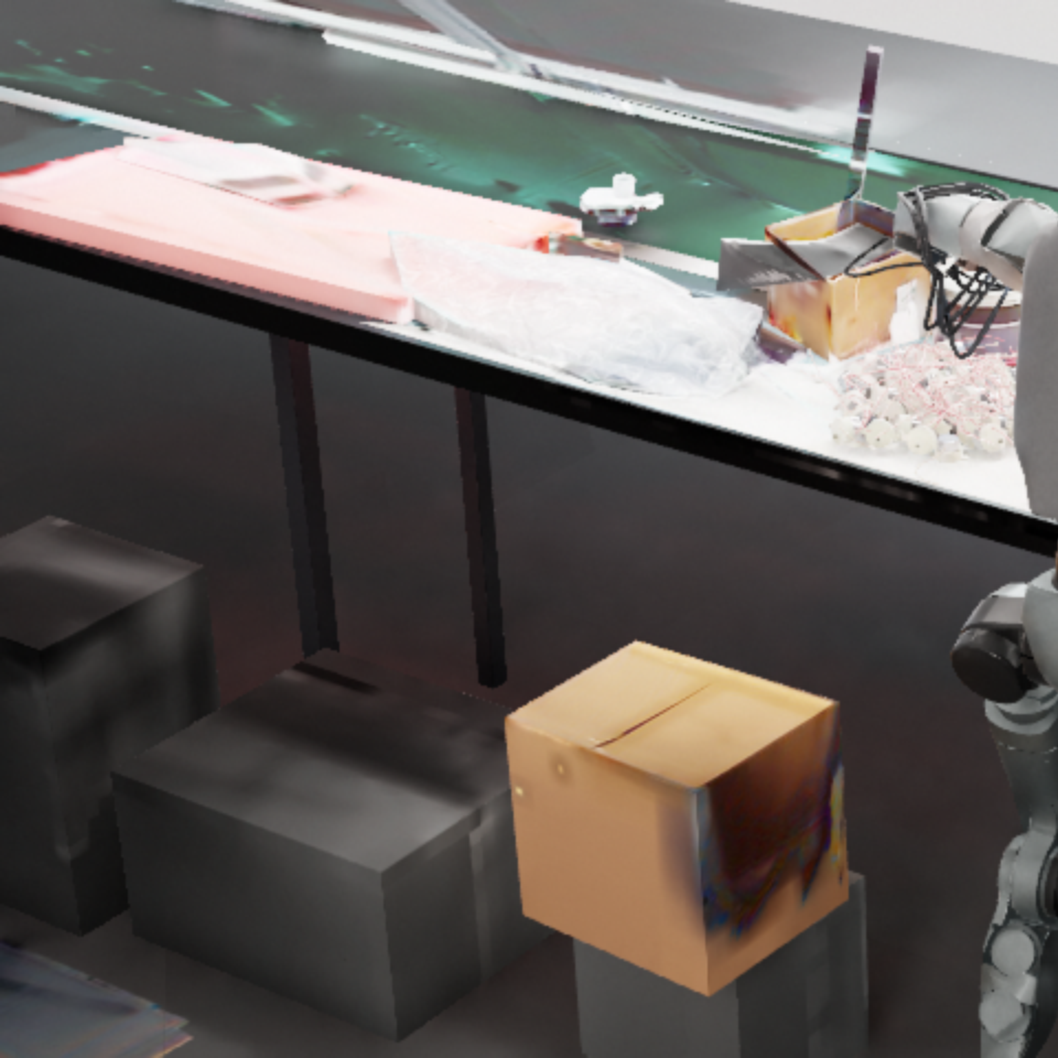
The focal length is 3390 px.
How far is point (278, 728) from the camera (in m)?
4.198
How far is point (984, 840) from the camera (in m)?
4.366
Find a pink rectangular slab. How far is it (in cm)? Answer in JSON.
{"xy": [265, 225], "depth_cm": 430.4}
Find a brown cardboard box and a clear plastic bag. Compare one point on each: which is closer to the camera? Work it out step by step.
Brown cardboard box: at (653, 792), depth ≈ 356.9 cm
Clear plastic bag: at (600, 298), depth ≈ 395.8 cm
Depths: 356.9 < 395.8
Closer to the camera: brown cardboard box
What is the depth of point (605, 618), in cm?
496.9
